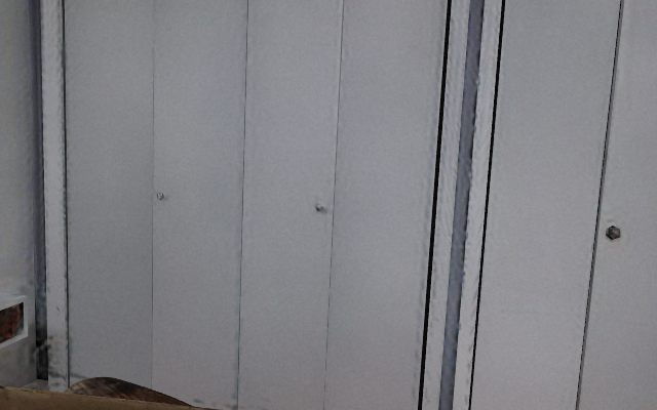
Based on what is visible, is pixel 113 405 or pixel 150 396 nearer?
pixel 113 405

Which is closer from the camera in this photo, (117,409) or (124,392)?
(117,409)

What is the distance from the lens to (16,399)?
0.40 m

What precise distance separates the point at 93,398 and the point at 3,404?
0.211 ft

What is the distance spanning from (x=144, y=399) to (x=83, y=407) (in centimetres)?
22.8

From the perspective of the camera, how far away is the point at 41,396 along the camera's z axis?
39.9 cm

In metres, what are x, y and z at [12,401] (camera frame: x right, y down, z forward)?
(-0.213, 0.133, 0.401)

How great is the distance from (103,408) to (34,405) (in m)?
0.05

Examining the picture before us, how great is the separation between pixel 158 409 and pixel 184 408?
18 millimetres

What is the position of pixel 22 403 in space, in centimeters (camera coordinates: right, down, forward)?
(-20.6, 13.4, 40.1)

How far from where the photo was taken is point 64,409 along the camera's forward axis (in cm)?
39.8

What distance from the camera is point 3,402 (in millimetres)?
402

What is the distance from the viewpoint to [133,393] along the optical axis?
625 millimetres

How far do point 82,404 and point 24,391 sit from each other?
0.136ft

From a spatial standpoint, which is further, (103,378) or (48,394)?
(103,378)

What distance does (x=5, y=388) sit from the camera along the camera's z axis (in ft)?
1.32

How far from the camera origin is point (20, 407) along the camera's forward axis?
401 mm

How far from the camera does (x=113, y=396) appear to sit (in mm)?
617

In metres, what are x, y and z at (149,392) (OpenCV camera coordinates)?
(-0.189, 0.198, 0.629)

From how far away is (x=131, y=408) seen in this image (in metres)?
0.39
